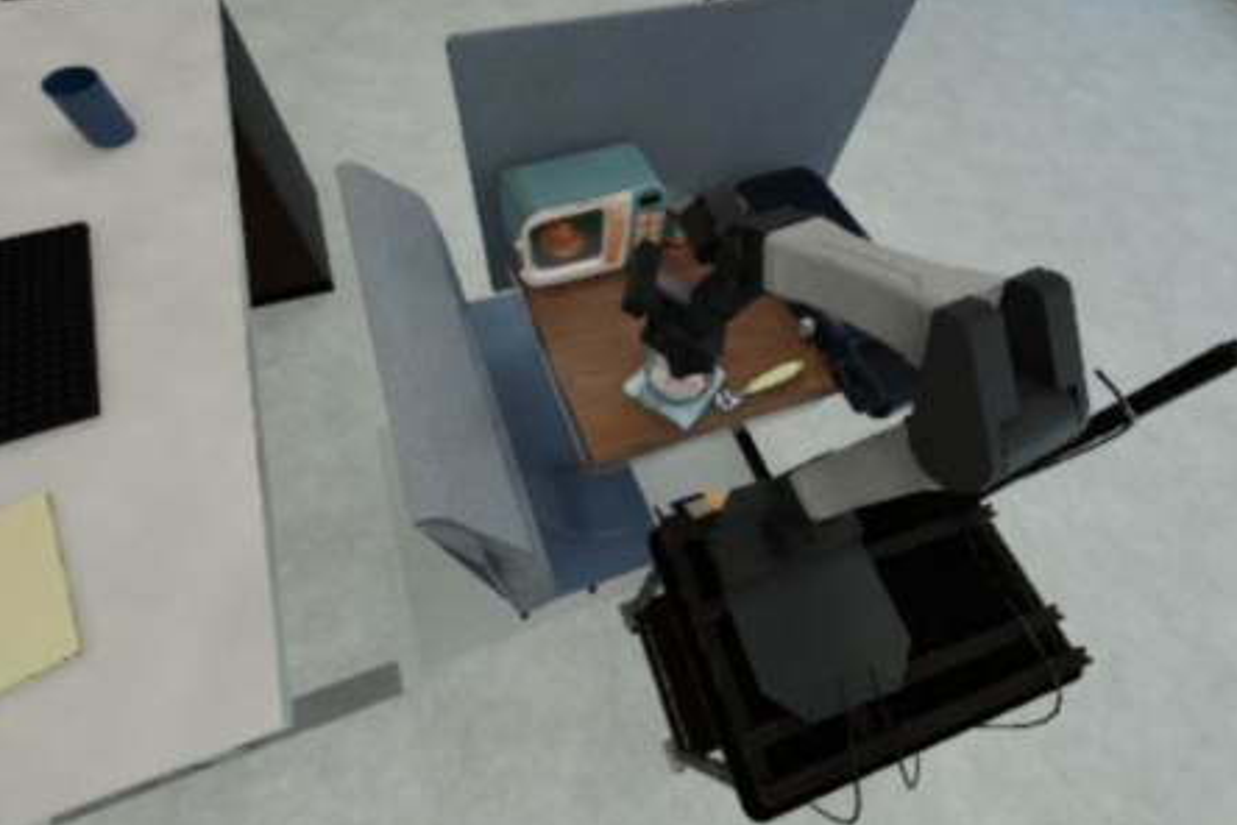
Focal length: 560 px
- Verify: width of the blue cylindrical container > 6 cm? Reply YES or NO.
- YES
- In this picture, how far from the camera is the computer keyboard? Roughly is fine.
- 79 cm
